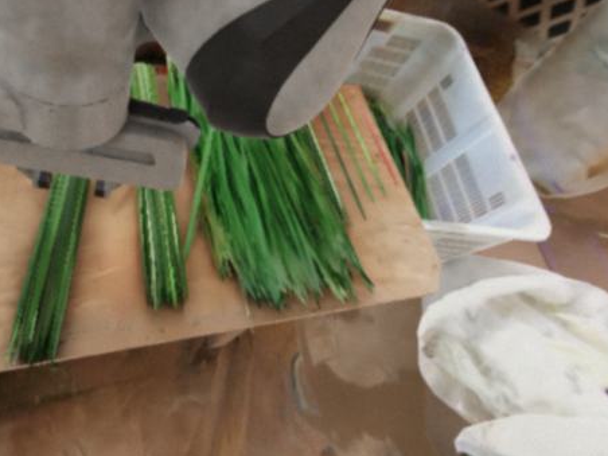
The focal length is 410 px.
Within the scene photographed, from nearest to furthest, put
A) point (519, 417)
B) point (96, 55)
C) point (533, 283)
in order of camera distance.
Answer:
point (96, 55) < point (519, 417) < point (533, 283)

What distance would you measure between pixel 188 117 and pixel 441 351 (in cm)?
78.0

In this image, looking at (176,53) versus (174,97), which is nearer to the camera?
(176,53)

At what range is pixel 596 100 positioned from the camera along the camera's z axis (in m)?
1.311

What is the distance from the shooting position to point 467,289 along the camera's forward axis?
1022 millimetres

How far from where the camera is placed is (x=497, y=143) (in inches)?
43.77

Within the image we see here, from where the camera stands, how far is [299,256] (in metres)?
0.471

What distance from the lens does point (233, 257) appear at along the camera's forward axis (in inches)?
17.44

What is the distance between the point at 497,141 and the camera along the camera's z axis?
111.2 centimetres

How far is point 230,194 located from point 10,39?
0.299 m

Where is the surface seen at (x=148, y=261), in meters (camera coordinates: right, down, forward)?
(-0.165, 0.034, 0.388)

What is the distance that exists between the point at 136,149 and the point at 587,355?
94.4cm

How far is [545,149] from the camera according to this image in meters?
1.441

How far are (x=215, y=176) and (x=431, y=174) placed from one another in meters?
0.916

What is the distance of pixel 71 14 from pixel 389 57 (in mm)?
1205

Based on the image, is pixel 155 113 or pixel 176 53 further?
pixel 155 113

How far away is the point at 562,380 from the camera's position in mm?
877

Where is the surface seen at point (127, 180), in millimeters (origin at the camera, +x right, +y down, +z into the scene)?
(-165, -43, 337)

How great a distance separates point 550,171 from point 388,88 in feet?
1.795

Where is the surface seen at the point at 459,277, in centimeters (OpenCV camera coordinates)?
(31.6, 11.2, 105.0)

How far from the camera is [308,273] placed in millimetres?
467

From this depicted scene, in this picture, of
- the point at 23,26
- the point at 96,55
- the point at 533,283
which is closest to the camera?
the point at 23,26

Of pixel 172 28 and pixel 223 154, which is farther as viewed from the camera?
pixel 223 154
